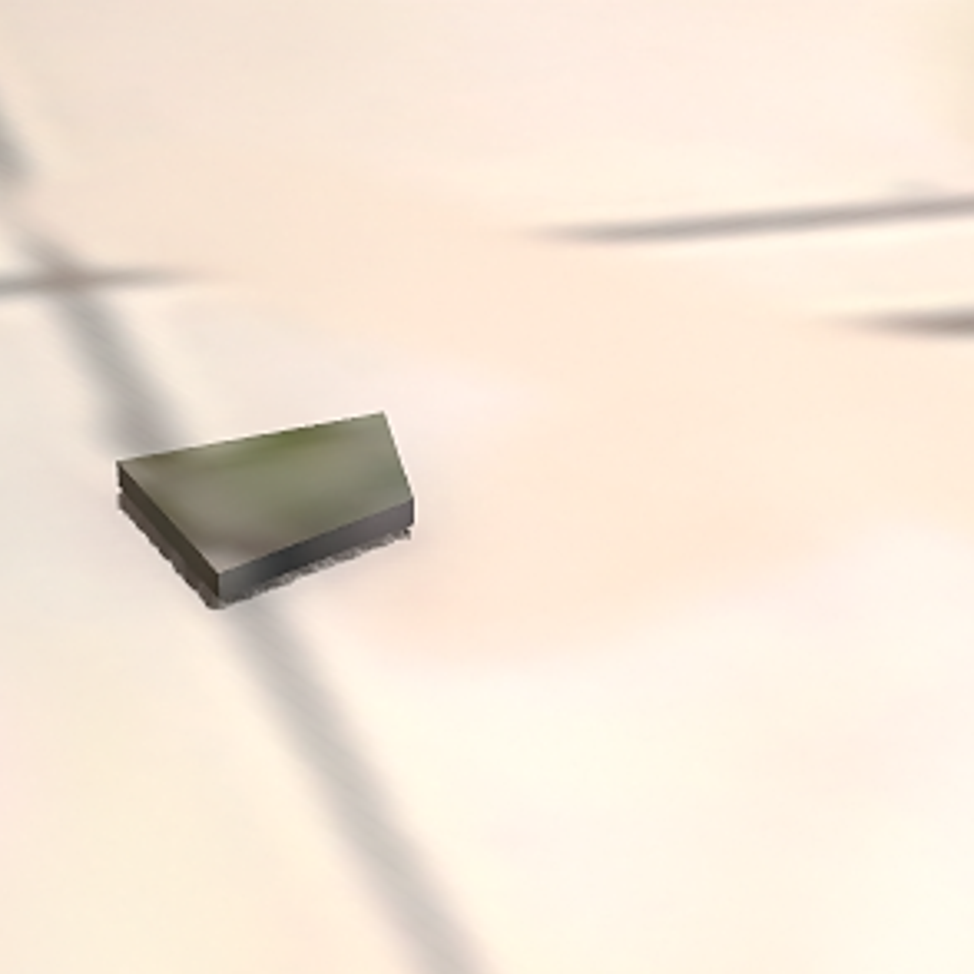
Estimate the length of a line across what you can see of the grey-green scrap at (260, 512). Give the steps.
Actual span ≈ 1.7 cm
Opposite edges: (159, 531), (410, 485)
Apparent span = √((410 - 159)² + (531 - 485)²) = 255 px
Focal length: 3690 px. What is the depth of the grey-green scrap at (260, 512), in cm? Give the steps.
Distance = focal length · actual span / apparent span = 3690 · 1.7 / 255 = 24.6 cm
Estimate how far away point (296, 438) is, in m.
0.257
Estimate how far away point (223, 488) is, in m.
0.249
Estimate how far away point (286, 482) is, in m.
0.251
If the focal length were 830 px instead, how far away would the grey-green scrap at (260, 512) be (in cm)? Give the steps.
Distance = focal length · actual span / apparent span = 830 · 1.7 / 255 = 5.5 cm
